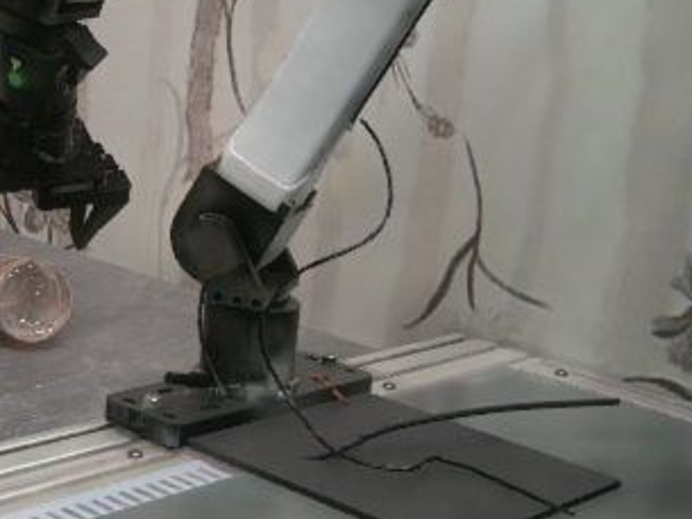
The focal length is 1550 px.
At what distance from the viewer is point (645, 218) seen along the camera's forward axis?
121.1 cm

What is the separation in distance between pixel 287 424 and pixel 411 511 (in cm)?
14.6

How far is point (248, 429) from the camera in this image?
98.8 centimetres

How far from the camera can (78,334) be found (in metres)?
1.195

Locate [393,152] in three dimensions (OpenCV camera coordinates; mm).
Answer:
(40, -91, 1347)

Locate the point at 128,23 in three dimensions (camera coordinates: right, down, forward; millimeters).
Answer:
(-213, -232, 1519)

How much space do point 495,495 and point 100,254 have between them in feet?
2.458

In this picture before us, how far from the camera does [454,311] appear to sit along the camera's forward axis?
1.324 metres

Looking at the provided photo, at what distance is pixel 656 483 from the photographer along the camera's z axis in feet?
3.268

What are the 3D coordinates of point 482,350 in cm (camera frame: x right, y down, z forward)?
(11.0, 7.4, 128.5)

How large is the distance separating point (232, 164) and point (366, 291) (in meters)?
0.413

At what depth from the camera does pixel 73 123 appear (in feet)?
3.510

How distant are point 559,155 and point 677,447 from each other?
28.0 centimetres

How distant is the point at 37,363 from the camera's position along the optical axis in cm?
111.0

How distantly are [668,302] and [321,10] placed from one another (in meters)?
0.400

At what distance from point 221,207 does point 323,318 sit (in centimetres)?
43.0

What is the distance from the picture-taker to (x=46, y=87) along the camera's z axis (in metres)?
1.019

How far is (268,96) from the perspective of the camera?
980mm
